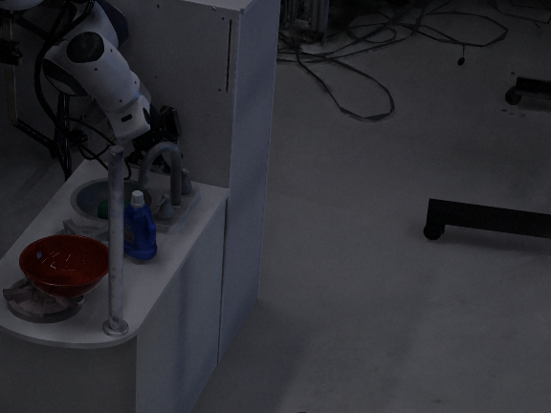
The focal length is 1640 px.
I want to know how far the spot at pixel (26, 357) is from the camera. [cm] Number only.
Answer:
292
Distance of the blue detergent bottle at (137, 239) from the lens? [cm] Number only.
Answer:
295
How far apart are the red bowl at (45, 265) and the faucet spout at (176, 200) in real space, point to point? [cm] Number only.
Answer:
33
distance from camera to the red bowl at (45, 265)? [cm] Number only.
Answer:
287
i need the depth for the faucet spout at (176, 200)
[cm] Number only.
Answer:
310
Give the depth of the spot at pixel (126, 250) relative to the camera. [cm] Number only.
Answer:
297
